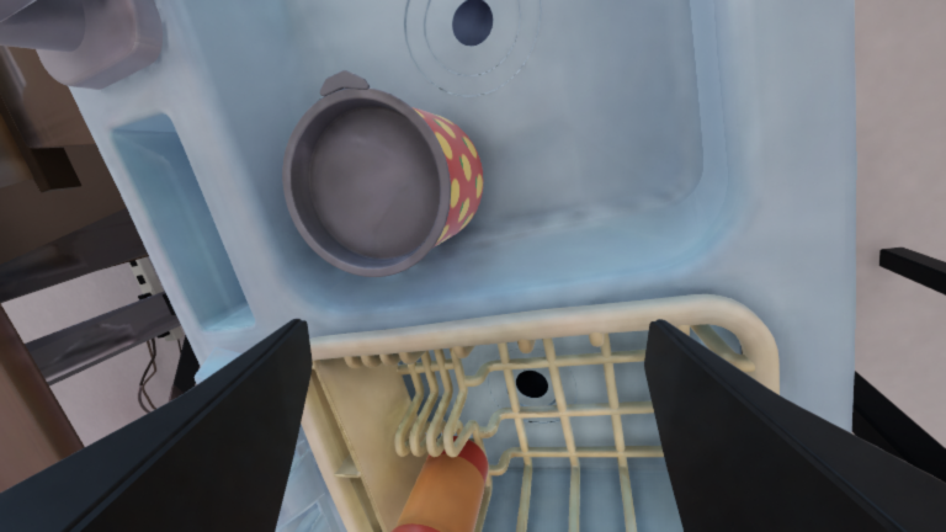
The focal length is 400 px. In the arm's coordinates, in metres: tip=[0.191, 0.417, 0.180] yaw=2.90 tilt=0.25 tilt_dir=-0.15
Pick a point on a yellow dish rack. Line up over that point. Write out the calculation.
Yellow dish rack: at (365, 459)
Spot straight below the gripper: (533, 231)
Gap right in the image ≈ -0.068 m
Gap up in the image ≈ -0.101 m
Image right, in the arm's axes = (cos(yaw), sin(yaw)) = (cos(2.90), sin(2.90)) = (-0.971, 0.239)
Image up, in the arm's axes = (-sin(yaw), cos(yaw)) = (-0.239, -0.971)
Move = gap right * image right + gap up * image up = -0.068 * (-0.971, 0.239) + (-0.101) * (-0.239, -0.971) = (0.090, 0.082) m
Goal = tip + move = (0.191, 0.417) + (0.090, 0.082) = (0.281, 0.499) m
Length of the move = sqrt(0.090^2 + 0.082^2) = 0.122 m
Already lined up (within 0.02 m)? 0.122 >= 0.02, so no
